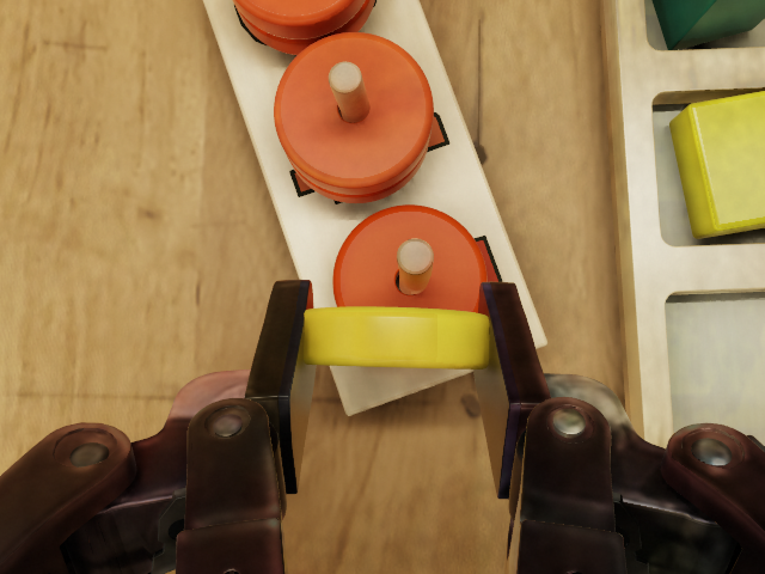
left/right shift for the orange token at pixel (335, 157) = 0.013 m left.
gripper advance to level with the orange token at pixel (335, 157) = 0.035 m.
